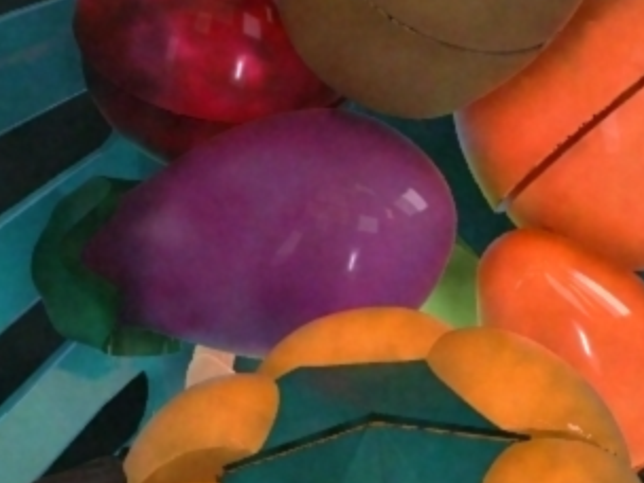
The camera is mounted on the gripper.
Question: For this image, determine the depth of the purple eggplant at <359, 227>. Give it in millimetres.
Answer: 173 mm

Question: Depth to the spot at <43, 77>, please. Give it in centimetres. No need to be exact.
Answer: 20 cm

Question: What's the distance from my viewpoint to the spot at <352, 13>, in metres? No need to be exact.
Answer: 0.17 m

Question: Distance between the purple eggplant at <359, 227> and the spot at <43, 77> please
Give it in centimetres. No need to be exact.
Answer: 6 cm

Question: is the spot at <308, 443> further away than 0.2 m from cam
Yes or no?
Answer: no

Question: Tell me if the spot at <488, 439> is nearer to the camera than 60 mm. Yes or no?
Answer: no

